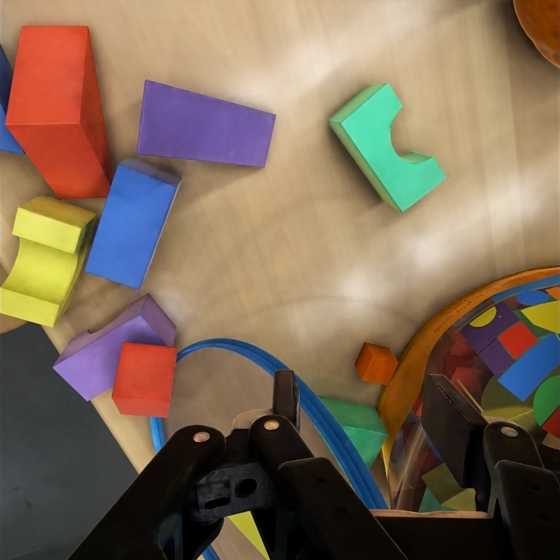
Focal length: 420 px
depth to the small red block at (143, 396) (centimetres): 27.3
viewer distance to the small yellow arch block at (33, 272) (centimetres): 28.6
closer to camera (the purple block at (244, 133) vs the point at (16, 425)): purple block at (244, 133)
the green arch block at (355, 124) z distance from camera (centimetres): 26.3
nearest pick (the small blue block at (150, 186), the point at (450, 404)): point at (450, 404)
the point at (106, 146) z-depth (centimetres): 27.9
